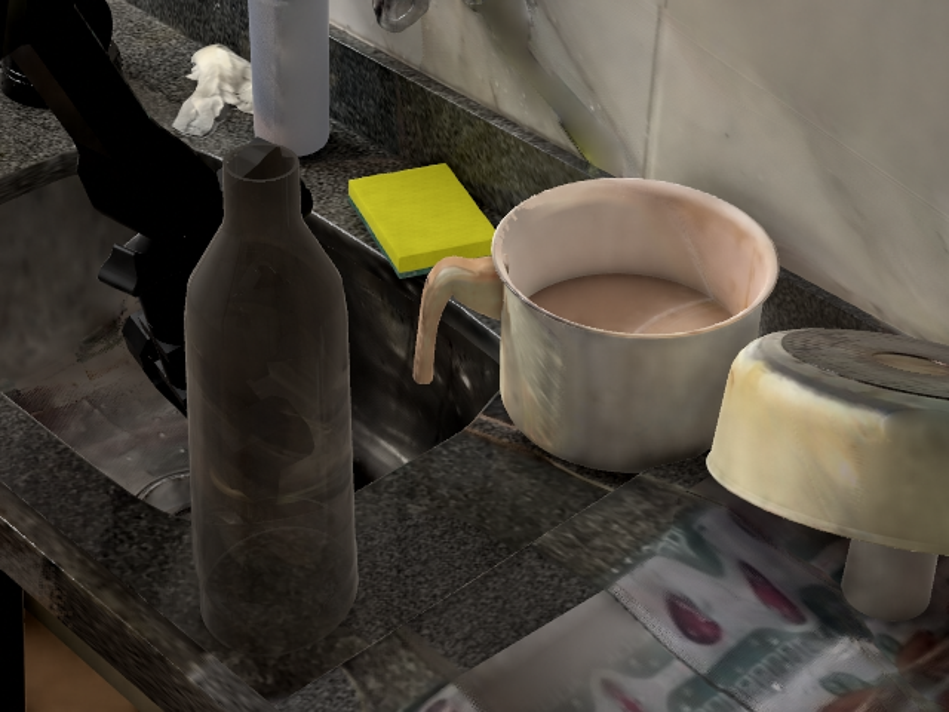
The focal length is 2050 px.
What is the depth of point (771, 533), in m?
1.16
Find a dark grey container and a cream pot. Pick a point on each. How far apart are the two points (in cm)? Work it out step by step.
Dark grey container: at (242, 321), depth ≈ 97.8 cm
Cream pot: at (605, 384), depth ≈ 117.1 cm
Difference across the image ≈ 18.9 cm
Depth difference = 117.1 - 97.8 = 19.3 cm
Distance = √(difference across the image² + depth difference²) = √(18.9² + 19.3²) = 27.0 cm
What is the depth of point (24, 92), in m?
1.55
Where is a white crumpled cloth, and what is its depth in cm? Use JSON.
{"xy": [223, 74], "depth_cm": 156.8}
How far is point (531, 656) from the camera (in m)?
1.06
